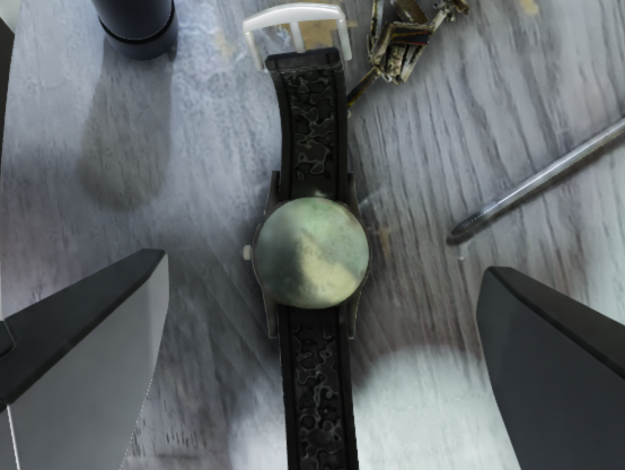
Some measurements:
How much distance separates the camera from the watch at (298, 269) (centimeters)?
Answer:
The camera is 22.3 centimeters from the watch at (298, 269).
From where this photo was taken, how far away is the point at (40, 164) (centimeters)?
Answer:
About 23.2 centimeters.
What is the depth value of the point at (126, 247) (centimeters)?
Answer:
23.2 centimeters, roughly.
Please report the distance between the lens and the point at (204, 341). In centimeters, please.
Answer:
23.1 centimeters from the camera.
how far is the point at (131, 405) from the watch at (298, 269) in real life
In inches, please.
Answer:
Looks like 5.3 inches.
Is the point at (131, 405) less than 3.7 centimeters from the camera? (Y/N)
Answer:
N
